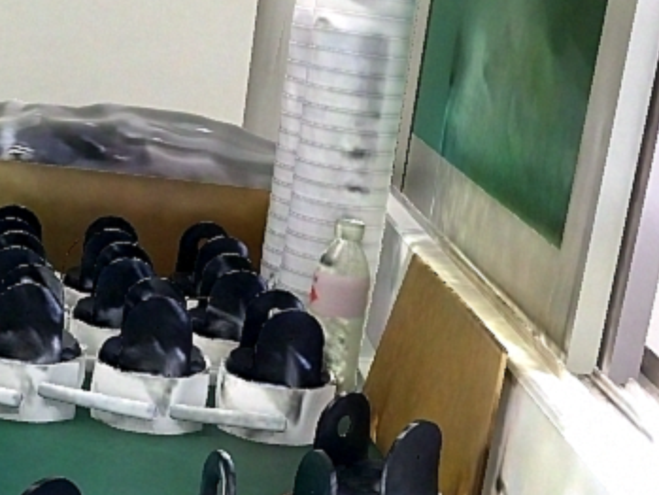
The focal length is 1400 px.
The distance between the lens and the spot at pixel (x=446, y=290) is 4.5 ft.
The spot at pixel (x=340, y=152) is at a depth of 5.2 ft.
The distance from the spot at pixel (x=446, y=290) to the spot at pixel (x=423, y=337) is 0.2 ft.
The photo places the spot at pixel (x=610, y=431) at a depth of 3.3 ft.
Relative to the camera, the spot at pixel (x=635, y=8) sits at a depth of 3.5 ft.
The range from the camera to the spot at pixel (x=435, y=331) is 4.5 ft.
